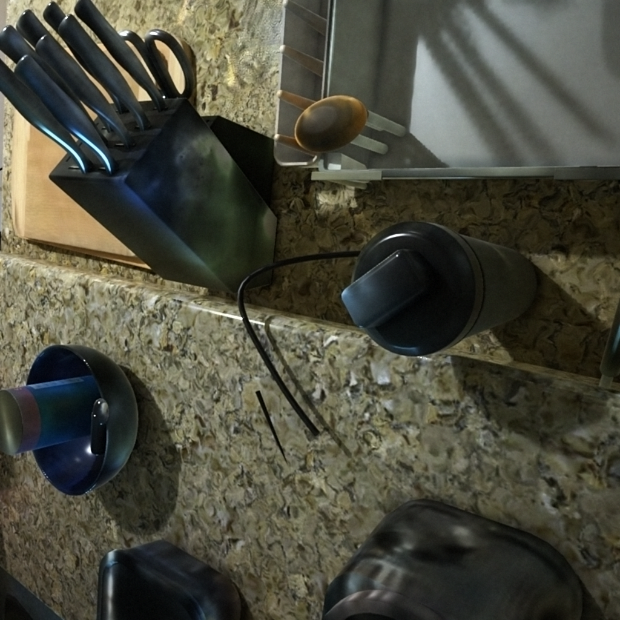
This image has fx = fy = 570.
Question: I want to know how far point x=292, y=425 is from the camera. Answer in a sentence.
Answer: Point x=292, y=425 sits about 21.6 inches away.

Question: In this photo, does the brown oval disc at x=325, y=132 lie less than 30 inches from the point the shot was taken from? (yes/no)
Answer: yes

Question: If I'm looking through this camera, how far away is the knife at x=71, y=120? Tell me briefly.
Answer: 18.7 inches from the camera.

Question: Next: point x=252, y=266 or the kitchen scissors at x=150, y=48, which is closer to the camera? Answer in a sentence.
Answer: It looks like the kitchen scissors at x=150, y=48 is nearer.

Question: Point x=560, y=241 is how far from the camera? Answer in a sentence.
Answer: I'd estimate 20.0 inches.

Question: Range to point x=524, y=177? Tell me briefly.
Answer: Approximately 17.3 inches.

